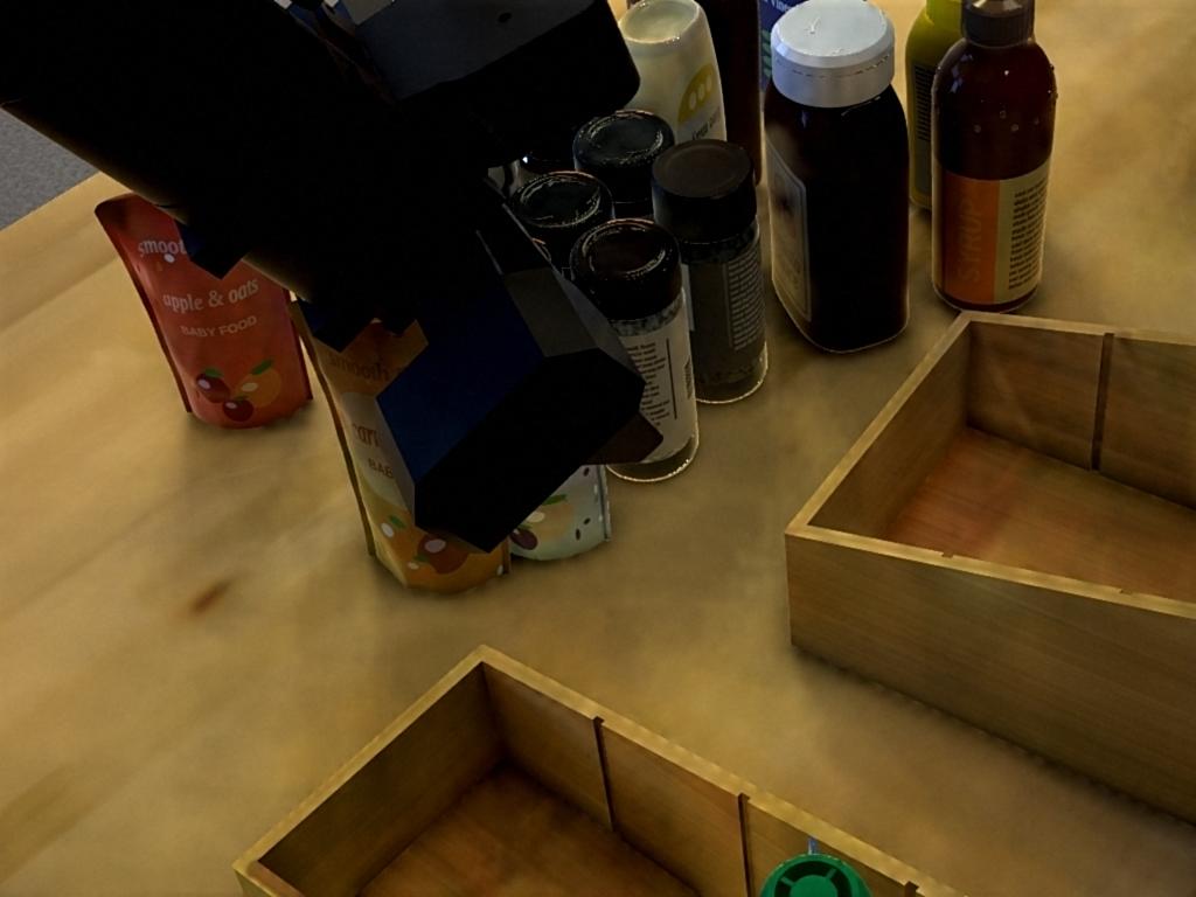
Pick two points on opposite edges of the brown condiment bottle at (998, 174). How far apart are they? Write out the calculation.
Actual size ≈ 5.1 cm
Endpoints: (932, 175), (1049, 174)
Size in the image = √((1049 − 932)² + (175 − 174)²) = 117 px
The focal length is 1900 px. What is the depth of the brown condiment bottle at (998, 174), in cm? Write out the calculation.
Distance from the camera = focal length × actual size / size in the image = 1900 × 5.1 / 117 = 82.8 cm
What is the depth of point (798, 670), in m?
0.746
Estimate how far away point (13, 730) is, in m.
0.768
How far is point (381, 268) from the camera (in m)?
0.471
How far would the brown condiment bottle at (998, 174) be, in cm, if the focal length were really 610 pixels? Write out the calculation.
Distance from the camera = focal length × actual size / size in the image = 610 × 5.1 / 117 = 26.6 cm
